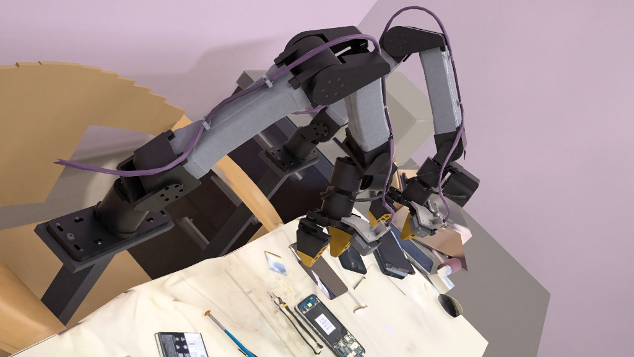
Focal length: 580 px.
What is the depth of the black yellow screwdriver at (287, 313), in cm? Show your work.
Actual size ≈ 13.0 cm
Edges: (268, 291), (320, 351)
Size in the image = √((320 − 268)² + (351 − 291)²) = 79 px
Distance from the camera = focal length × actual size ÷ size in the image = 580 × 13.0 ÷ 79 = 95.4 cm
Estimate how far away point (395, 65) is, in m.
1.247
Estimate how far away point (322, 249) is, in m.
1.039
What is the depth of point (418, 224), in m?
1.237
